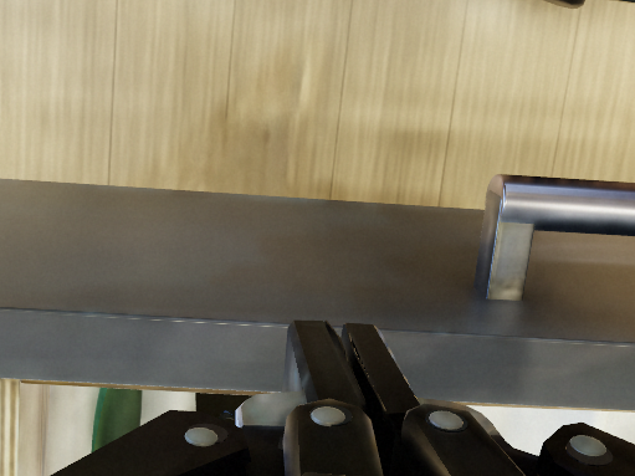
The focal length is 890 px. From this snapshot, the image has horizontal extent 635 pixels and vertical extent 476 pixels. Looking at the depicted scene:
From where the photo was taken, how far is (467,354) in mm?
235

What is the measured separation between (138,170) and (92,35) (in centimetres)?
17.0

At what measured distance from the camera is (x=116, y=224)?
30.3cm

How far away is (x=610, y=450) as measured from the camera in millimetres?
126

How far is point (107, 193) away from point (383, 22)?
775 millimetres

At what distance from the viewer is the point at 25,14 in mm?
1003

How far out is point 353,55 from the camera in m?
1.073

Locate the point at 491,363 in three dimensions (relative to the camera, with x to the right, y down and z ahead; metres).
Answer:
(0.044, 0.032, 0.236)

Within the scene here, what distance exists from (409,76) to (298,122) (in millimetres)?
144

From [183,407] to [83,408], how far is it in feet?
0.153

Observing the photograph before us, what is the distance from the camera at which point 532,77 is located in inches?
43.82

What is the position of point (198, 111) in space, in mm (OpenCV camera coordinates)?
(-144, -153, 1063)

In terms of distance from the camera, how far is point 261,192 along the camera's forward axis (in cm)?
110.2

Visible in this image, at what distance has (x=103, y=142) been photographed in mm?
1056

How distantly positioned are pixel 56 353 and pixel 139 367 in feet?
0.069

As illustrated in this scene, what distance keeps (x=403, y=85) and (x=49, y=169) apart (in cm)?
44.2

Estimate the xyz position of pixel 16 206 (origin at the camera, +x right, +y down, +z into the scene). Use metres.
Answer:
(-0.108, -0.011, 0.312)

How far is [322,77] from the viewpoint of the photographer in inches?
42.32
